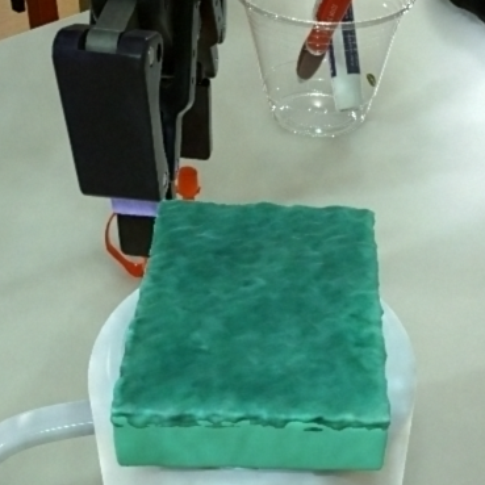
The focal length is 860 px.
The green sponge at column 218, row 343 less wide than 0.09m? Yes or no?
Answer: Yes
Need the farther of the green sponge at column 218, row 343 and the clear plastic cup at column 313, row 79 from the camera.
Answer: The clear plastic cup
